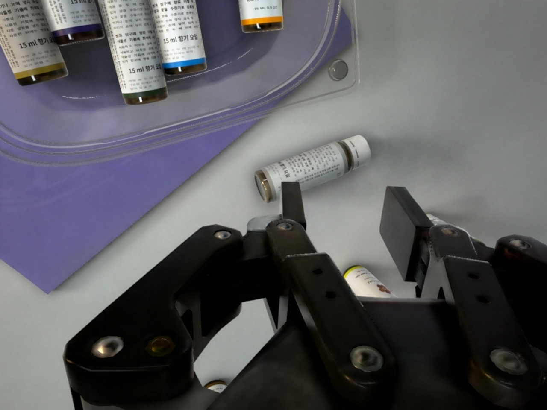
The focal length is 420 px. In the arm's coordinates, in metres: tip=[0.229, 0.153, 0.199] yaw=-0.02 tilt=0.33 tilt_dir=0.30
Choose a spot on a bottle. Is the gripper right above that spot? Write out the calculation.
Bottle: at (143, 68)
Spot straight below the gripper: (257, 146)
Error right in the picture ~ -0.071 m
Error up in the picture ~ 0.048 m
Picture right, in the arm's axes = (cos(yaw), sin(yaw)) = (cos(-0.02), sin(-0.02)) = (1.000, -0.020)
Picture up, in the arm's axes = (-sin(yaw), cos(yaw)) = (0.020, 1.000)
Move = error right * picture right + error up * picture up = -0.071 * (1.000, -0.020) + 0.048 * (0.020, 1.000) = (-0.070, 0.049) m
New position = tip + move = (0.229, 0.153) + (-0.070, 0.049) = (0.159, 0.202) m
Distance to move = sqrt((-0.070)**2 + 0.049**2) = 0.085 m
Lined up (within 0.02 m)? 0.085 >= 0.02, so no
